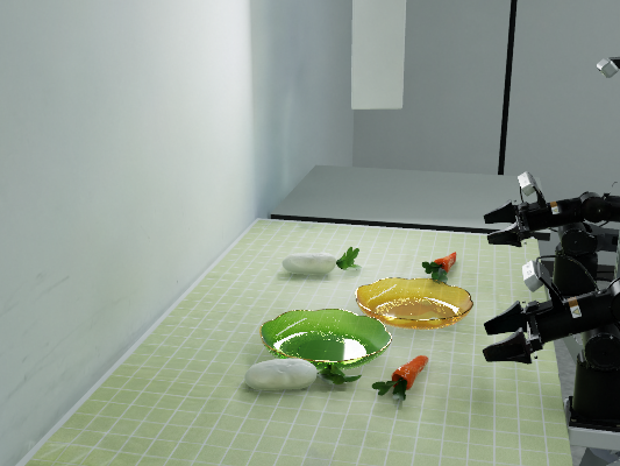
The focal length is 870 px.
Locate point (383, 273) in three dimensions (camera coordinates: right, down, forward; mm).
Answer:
(175, 96, 2090)

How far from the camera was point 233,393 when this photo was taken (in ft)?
4.86

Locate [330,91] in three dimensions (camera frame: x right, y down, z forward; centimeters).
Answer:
(8.7, -58.9, 363.9)

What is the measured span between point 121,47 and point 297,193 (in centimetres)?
134.0

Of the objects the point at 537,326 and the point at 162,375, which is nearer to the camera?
the point at 537,326

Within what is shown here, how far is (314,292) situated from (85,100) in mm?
743

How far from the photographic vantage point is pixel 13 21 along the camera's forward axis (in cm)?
118.7

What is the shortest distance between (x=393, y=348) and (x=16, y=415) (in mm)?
711

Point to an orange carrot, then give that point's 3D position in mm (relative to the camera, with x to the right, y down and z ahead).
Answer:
[408, 372], at (170, 239, 1501)

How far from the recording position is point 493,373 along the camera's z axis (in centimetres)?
157.4

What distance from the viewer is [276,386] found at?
1.49 m

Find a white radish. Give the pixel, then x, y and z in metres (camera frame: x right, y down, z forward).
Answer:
(292, 266), at (-0.041, 0.078, 2.047)

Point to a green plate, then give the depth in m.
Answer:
[311, 344], 1.677 m

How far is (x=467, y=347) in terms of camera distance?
168.1 centimetres

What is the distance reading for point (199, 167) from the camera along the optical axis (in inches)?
79.27

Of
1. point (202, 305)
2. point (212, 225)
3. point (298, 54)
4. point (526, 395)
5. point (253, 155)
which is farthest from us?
point (298, 54)

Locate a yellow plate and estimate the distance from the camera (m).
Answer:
(383,294), 1.918 m

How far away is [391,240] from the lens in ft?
7.69

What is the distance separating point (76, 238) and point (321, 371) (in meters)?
0.47

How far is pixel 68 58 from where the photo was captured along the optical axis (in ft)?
4.42

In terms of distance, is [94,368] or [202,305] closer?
[94,368]
